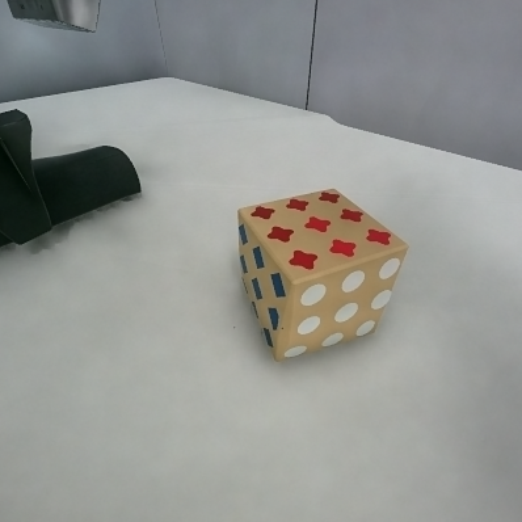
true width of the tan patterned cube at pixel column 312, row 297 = 7.9 cm.
